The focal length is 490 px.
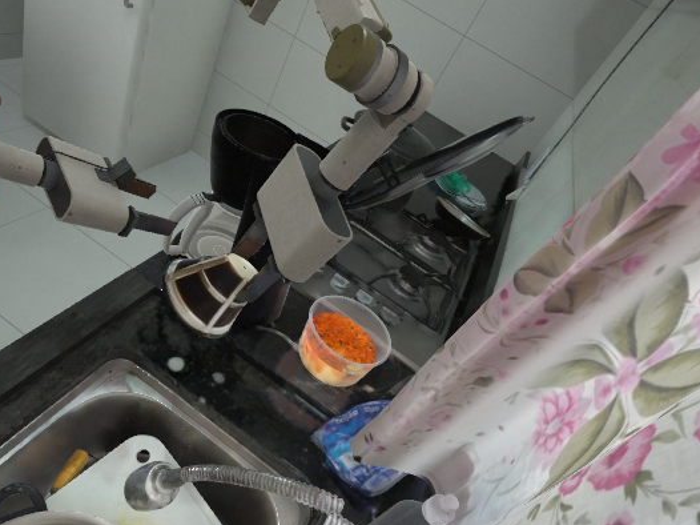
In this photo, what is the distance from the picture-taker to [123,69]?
2.10m

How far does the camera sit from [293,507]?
28.11 inches

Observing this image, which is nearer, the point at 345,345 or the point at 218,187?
the point at 218,187

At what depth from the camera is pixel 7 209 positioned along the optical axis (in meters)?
1.96

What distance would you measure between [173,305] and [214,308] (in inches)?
2.06

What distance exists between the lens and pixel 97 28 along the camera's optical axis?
2060 millimetres

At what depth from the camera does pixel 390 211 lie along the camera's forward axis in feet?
4.32

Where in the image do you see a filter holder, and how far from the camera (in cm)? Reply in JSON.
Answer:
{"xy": [214, 291], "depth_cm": 60.0}

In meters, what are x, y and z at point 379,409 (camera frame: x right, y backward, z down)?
(0.048, -0.805, 0.245)

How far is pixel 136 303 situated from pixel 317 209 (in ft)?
1.46

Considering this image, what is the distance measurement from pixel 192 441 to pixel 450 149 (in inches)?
23.74

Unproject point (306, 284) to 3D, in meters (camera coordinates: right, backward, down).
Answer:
(-0.093, -1.024, 0.048)

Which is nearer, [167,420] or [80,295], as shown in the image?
[167,420]

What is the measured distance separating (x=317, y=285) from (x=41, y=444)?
1.932 ft

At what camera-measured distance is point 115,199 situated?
2.063 ft

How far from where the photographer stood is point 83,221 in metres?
0.59

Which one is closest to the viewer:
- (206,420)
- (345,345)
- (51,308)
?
(206,420)

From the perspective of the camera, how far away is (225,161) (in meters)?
0.72
